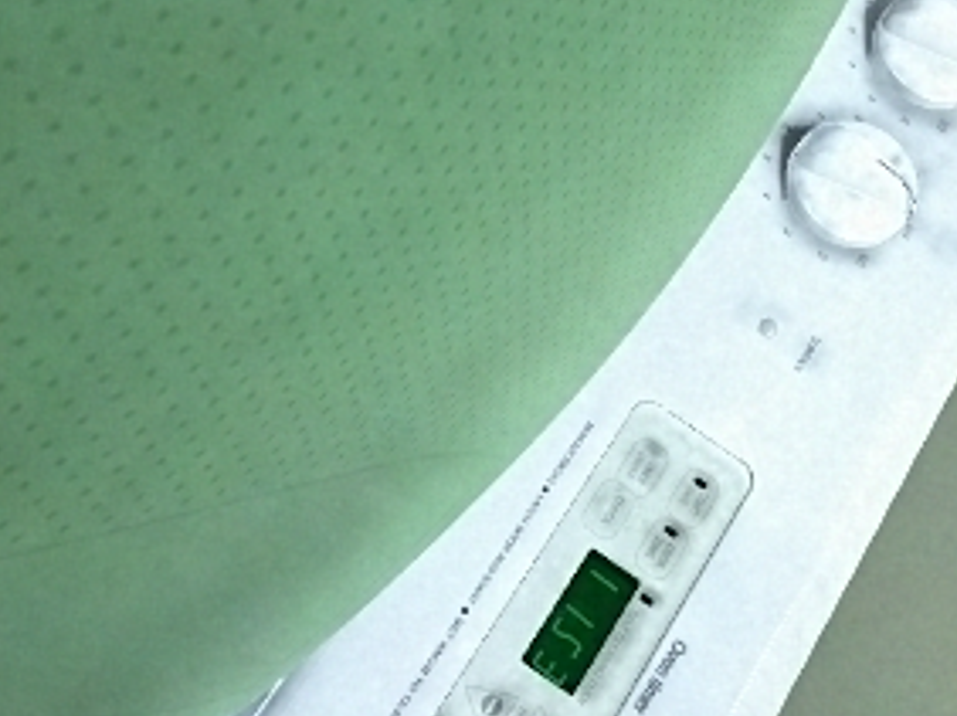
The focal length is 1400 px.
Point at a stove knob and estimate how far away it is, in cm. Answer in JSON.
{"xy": [836, 167], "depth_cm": 52.3}
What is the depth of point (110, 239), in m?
0.104
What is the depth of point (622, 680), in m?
0.461
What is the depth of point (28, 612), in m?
0.131
